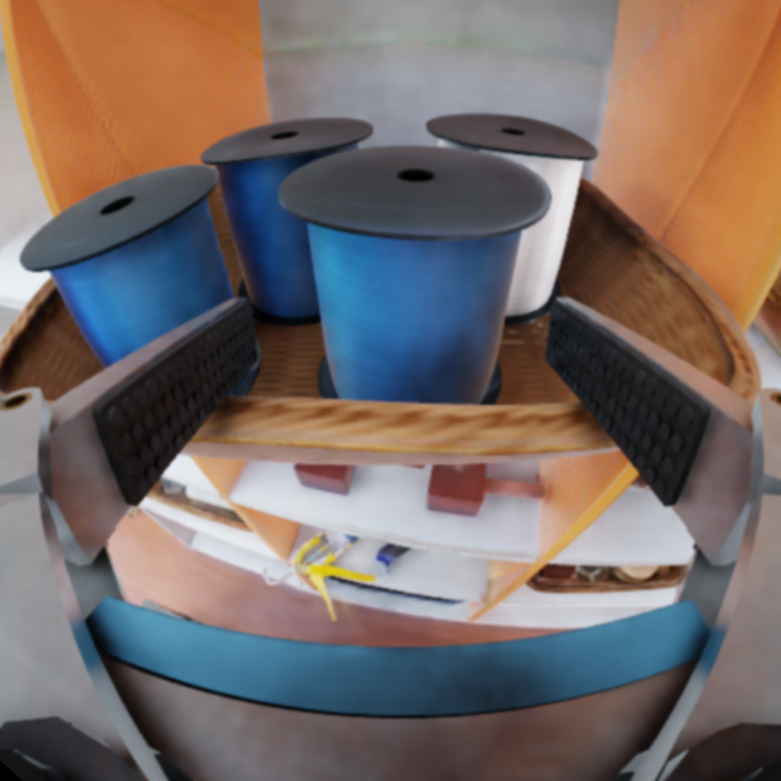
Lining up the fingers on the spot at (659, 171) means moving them 18.0 centimeters to the right and 7.7 centimeters up.
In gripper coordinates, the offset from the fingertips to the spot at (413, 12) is 1.2 centimeters to the right, 25.6 centimeters up and 27.3 centimeters forward.
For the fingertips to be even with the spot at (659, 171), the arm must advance 11.6 centimeters.
